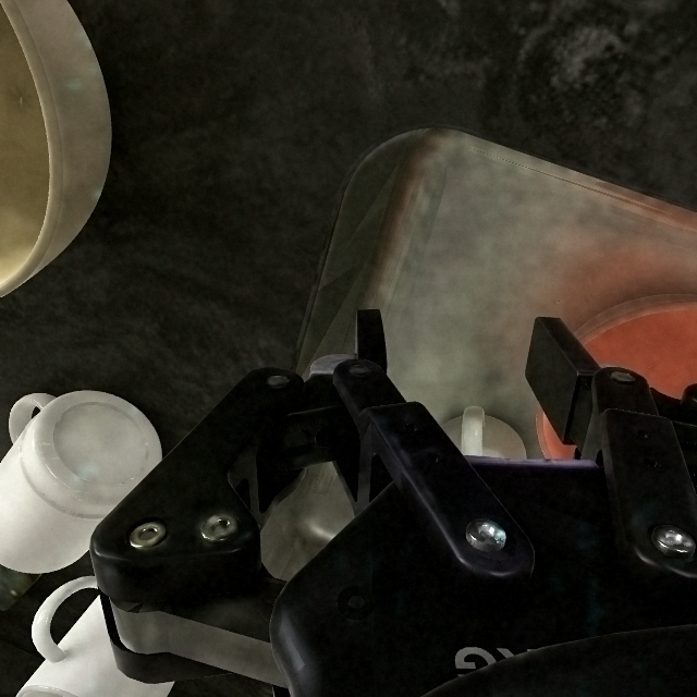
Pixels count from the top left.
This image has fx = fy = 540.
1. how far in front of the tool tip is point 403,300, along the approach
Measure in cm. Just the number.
21.7
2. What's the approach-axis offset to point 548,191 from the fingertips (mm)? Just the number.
196
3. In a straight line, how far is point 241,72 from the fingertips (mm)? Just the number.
141
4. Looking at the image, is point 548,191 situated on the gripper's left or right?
right
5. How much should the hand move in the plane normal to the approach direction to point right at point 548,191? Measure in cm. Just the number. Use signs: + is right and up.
9.0, 1.1
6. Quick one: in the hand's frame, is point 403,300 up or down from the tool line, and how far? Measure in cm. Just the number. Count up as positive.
-7.1
